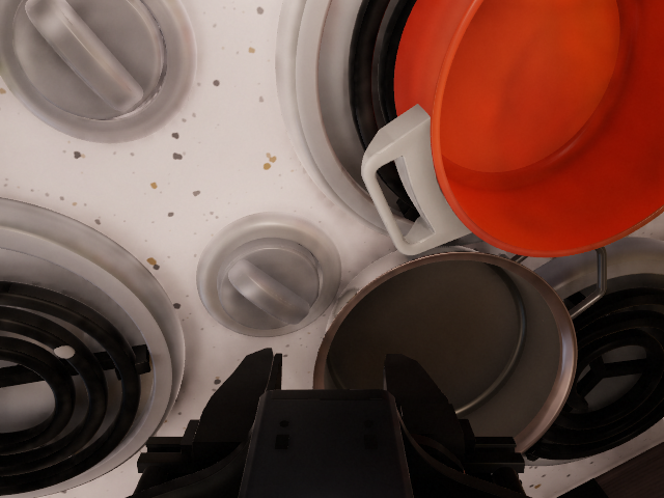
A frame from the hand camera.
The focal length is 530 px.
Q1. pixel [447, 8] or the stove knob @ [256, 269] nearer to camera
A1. pixel [447, 8]

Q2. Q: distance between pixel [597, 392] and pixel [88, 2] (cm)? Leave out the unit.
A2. 27.4

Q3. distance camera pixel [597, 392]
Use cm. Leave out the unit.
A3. 27.0

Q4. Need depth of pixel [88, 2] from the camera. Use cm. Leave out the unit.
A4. 13.6

